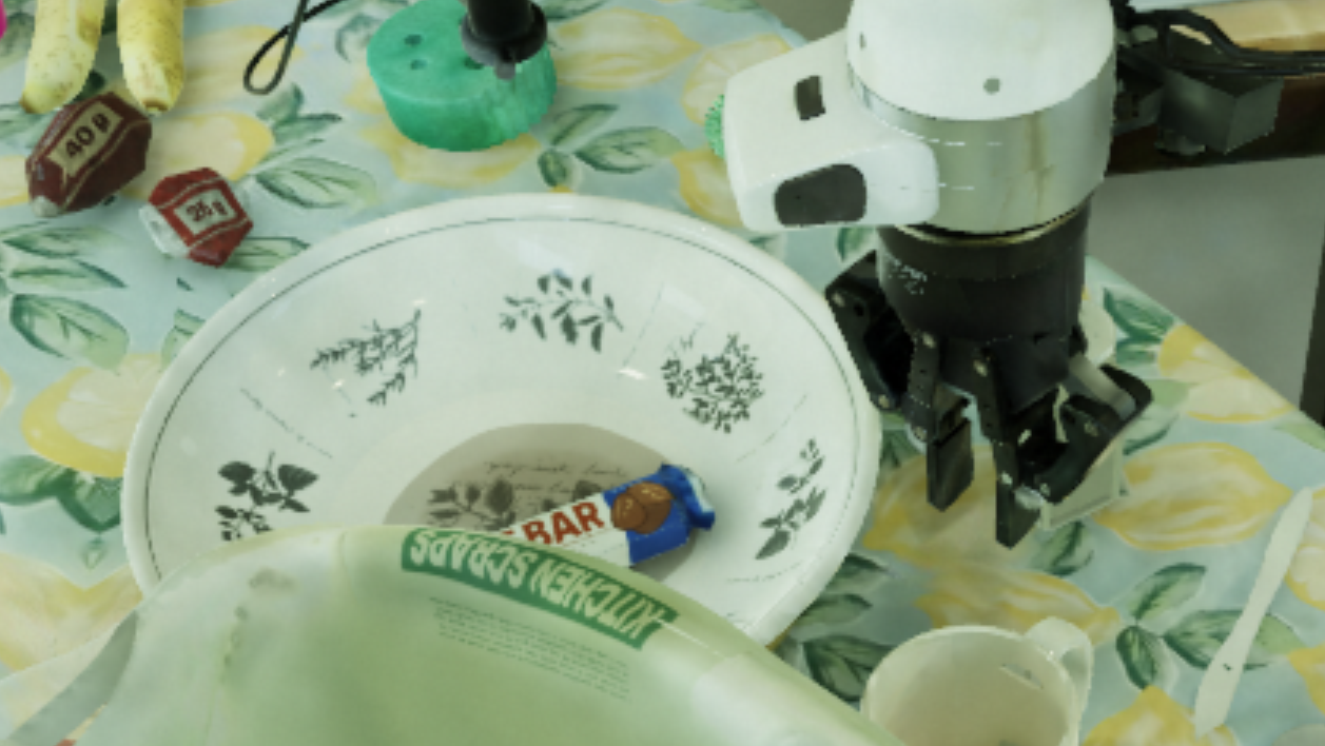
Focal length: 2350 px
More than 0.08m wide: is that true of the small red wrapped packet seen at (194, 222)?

no

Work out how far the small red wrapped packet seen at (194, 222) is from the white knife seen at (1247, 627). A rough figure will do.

~0.6m

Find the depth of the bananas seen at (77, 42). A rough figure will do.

~1.3m

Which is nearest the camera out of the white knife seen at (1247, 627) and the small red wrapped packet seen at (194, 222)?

the white knife

